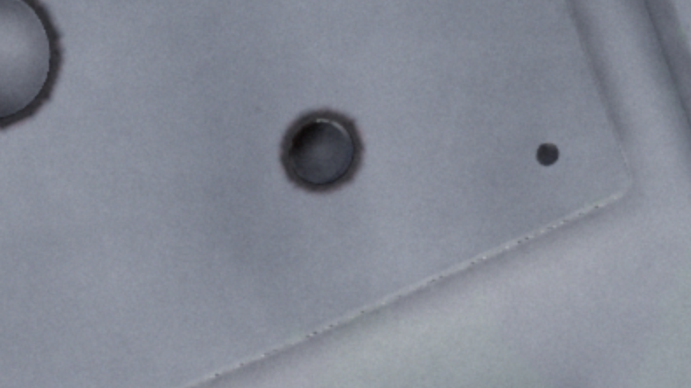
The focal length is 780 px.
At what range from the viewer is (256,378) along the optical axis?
0.403 feet

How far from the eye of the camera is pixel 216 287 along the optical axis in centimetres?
11.2

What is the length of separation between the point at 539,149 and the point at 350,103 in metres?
0.030

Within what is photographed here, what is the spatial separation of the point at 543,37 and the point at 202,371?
0.226ft

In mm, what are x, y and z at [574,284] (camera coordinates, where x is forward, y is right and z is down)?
(127, 37, 15)

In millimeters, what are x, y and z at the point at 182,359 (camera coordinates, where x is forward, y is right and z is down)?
(112, -24, 25)

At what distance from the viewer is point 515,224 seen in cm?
11.6

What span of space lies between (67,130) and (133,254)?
20mm

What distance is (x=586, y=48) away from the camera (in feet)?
0.408

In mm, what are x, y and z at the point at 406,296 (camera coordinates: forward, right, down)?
(124, 10, 17)

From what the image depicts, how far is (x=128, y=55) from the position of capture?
109 mm

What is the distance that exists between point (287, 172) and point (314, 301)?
0.064ft

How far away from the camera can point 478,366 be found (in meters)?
0.126

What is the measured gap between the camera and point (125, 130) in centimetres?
10.9

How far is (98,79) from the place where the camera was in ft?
0.357

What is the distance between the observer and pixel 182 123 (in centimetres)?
11.0

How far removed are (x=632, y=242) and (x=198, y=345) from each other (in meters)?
0.071
